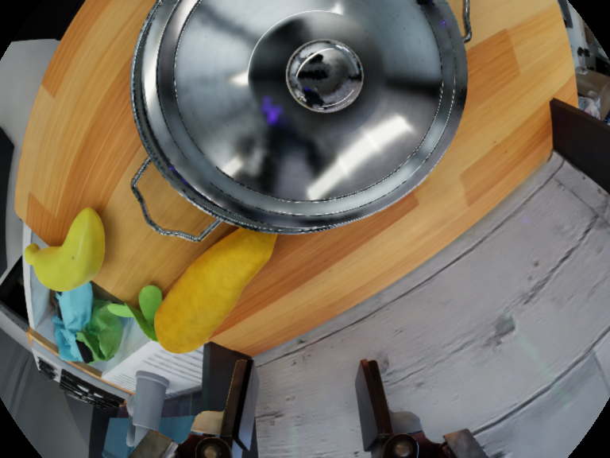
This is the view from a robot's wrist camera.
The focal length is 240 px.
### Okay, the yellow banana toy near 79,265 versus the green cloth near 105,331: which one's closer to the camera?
yellow banana toy

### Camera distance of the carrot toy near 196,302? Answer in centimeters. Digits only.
10.4

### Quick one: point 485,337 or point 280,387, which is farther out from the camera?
point 280,387

